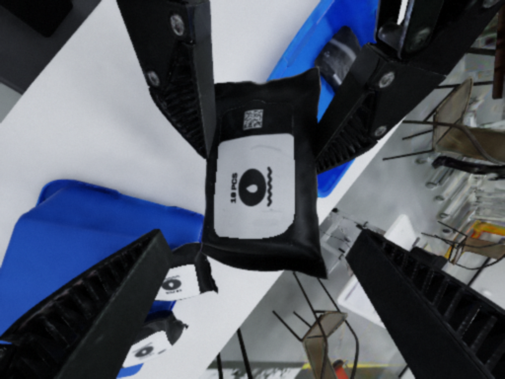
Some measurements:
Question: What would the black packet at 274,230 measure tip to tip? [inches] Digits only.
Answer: 5.3

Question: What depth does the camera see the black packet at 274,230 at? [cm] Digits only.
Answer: 8.6

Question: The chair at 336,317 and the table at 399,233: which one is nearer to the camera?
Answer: table

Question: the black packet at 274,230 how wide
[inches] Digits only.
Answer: 3.0

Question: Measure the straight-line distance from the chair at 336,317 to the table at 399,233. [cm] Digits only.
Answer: 119.0

